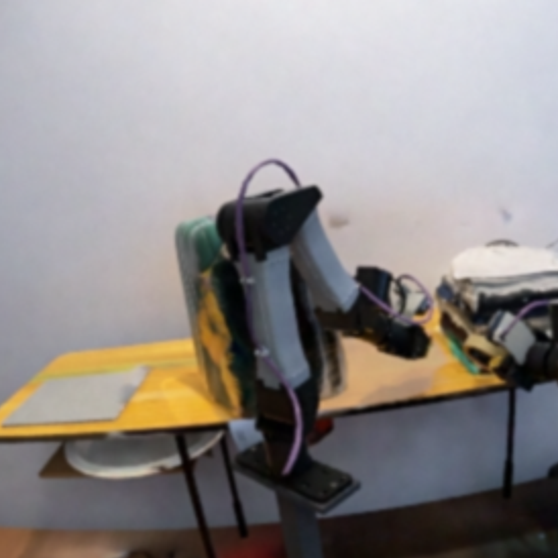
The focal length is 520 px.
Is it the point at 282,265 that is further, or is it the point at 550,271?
the point at 550,271

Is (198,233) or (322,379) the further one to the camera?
(322,379)

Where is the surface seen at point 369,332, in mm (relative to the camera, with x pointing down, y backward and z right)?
(91, -863, 154)

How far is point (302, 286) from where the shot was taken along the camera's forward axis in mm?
918

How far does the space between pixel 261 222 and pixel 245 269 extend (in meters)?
0.071

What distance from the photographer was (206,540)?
3.680 ft

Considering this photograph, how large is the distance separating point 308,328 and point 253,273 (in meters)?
0.296

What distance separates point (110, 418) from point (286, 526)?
0.452m

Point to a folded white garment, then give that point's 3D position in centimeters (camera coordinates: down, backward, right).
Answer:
[499,273], at (-1.2, -95.0, 43.4)

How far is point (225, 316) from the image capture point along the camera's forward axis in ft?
2.948

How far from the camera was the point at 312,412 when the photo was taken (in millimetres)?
714

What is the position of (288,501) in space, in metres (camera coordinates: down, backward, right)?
(0.340, -0.736, 0.013)

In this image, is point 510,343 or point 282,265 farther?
point 510,343

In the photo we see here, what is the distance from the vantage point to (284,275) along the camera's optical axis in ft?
2.245

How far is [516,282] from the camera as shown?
0.924 metres

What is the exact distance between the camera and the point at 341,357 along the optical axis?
3.225 ft

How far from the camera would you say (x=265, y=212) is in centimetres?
62.4

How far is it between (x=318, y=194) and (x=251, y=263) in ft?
0.449
